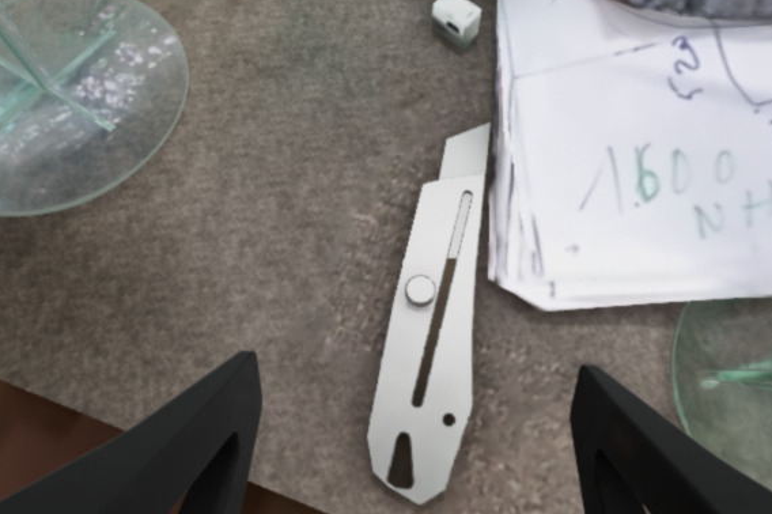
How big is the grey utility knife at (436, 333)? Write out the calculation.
Physical size: about 17.4 cm
Opposite edges: (404, 496), (477, 126)
Size in pixels = sqrt((477 - 404)^2 + (496 - 126)^2) = 377 px
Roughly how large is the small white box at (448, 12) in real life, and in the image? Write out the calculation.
Physical size: about 2.9 cm
Opposite edges: (433, 2), (476, 32)
Size in pixels = sqrt((476 - 433)^2 + (32 - 2)^2) = 52 px
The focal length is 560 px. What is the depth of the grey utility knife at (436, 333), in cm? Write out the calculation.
Distance = focal length * physical size / size in pixels = 560 * 17.4 / 377 = 25.8 cm
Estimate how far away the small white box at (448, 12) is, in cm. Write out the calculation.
Distance = focal length * physical size / size in pixels = 560 * 2.9 / 52 = 31.2 cm
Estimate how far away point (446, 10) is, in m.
0.306
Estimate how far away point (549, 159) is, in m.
0.262
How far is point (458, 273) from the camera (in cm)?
25.4
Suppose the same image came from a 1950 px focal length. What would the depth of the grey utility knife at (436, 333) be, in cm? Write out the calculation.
Distance = focal length * physical size / size in pixels = 1950 * 17.4 / 377 = 90.0 cm
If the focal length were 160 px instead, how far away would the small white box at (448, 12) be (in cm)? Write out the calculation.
Distance = focal length * physical size / size in pixels = 160 * 2.9 / 52 = 8.9 cm
